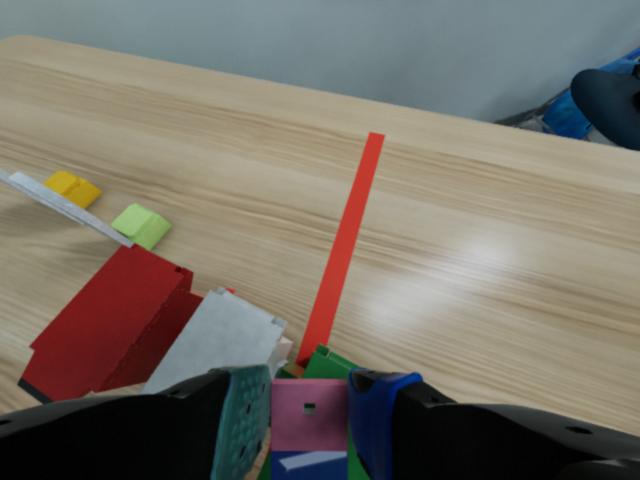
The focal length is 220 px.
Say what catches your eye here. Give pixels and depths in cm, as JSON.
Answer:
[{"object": "rectangular slab", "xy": [305, 444], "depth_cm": 7.4}]

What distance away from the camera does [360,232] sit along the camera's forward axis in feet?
0.729

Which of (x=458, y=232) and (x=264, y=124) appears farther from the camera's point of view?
(x=264, y=124)

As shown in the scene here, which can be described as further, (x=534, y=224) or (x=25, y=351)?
(x=534, y=224)

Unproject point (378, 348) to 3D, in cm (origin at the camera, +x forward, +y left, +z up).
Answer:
(17.8, -4.7, -8.7)

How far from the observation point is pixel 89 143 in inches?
10.85

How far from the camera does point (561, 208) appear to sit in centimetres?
23.4

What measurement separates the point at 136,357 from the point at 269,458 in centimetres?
8.4

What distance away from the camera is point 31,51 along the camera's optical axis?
366 mm

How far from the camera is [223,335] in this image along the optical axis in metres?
0.111

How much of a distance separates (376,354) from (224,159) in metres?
0.261

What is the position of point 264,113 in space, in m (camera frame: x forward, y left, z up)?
(0.299, 0.075, 0.171)

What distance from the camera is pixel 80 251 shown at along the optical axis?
0.702ft

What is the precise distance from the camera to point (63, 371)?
0.105 metres

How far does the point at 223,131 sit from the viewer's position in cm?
28.4

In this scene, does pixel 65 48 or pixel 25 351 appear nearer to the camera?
pixel 25 351

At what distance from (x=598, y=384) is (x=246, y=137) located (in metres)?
0.402

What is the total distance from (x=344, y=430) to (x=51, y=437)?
2.91 inches
